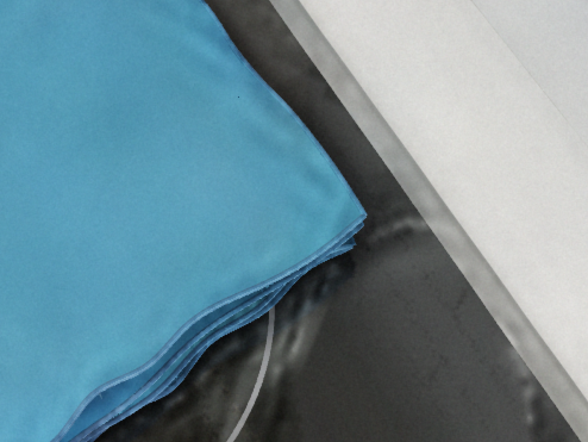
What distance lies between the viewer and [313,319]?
0.782ft

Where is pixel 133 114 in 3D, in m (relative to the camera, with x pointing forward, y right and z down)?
(0.248, -0.034, -0.023)

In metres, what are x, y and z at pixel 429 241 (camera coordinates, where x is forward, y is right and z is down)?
(0.248, 0.028, 0.004)

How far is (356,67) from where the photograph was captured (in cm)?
27.1

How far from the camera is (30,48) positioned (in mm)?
255

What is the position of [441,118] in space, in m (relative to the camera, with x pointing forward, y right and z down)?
(0.266, 0.033, -0.023)

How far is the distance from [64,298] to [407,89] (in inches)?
3.74

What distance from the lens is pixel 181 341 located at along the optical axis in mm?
223

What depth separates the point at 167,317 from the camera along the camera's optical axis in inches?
8.71

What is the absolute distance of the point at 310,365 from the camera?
0.234 metres

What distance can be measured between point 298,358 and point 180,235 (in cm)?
3.4

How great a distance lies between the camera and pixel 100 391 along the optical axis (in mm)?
211

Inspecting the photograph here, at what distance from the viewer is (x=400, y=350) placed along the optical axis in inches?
9.31

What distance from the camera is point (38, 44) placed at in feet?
0.839

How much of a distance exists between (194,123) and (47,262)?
44 mm

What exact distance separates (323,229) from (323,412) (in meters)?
0.036
